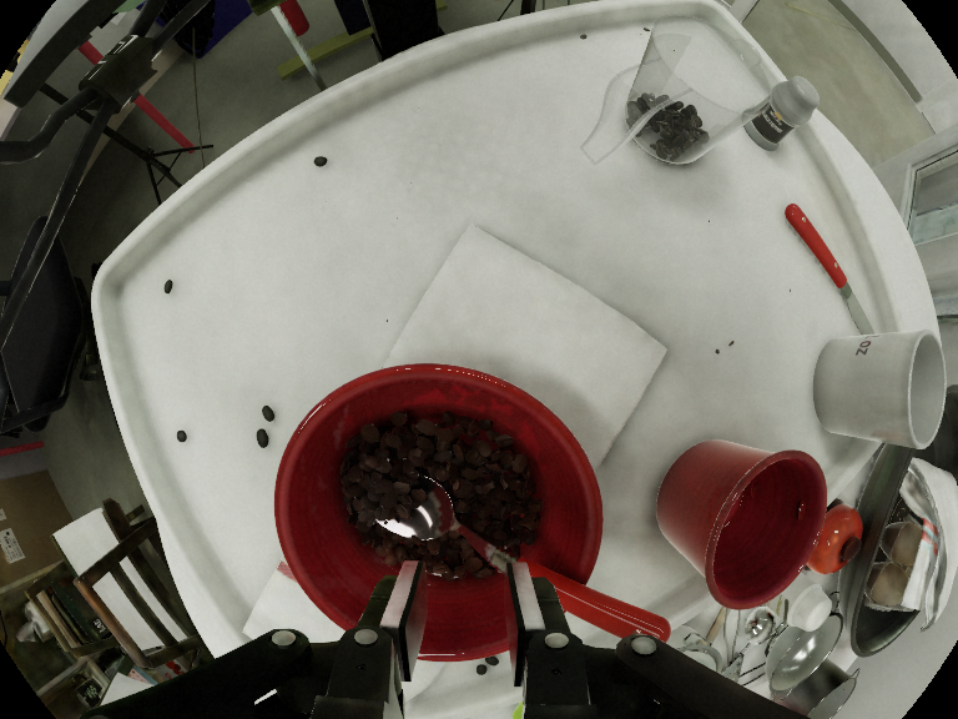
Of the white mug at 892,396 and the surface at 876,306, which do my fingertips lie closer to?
the white mug at 892,396
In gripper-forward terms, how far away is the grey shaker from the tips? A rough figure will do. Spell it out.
five centimetres
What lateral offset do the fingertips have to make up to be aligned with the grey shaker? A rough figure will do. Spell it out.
twenty-four centimetres to the right
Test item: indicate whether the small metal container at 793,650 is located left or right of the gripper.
right
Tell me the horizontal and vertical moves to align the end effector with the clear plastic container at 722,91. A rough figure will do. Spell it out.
seventeen centimetres to the right, twenty-six centimetres up
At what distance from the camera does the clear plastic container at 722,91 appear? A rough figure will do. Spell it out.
eighteen centimetres
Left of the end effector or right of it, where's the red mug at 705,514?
right
